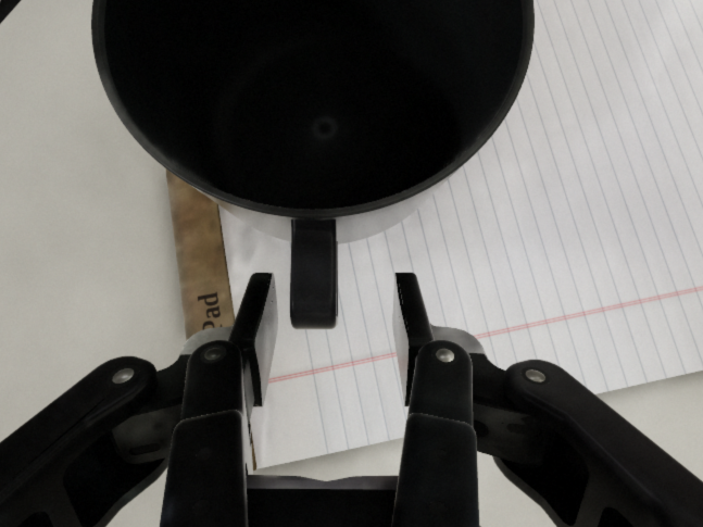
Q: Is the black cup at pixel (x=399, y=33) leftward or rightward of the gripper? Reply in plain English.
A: The side of the gripper that the black cup at pixel (x=399, y=33) is on is the right.
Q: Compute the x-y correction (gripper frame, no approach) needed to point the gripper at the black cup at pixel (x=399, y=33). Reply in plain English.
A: The in-plane displacement from the gripper axis to the black cup at pixel (x=399, y=33) amounts to 2.9cm right and 8.2cm up.
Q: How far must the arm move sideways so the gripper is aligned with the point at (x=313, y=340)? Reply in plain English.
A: Measured left/right from the fingertips, the point at (x=313, y=340) sits 1.0cm left.
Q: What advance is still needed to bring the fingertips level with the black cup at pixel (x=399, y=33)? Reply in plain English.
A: The fingertips would draw level with the black cup at pixel (x=399, y=33) after a forward move of 10.0cm.
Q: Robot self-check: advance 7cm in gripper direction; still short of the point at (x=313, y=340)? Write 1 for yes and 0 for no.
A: 0
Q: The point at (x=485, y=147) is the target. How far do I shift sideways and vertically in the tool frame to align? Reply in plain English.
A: The alignment correction needed for the point at (x=485, y=147) in the tool frame is 7.0cm right and 3.2cm up.
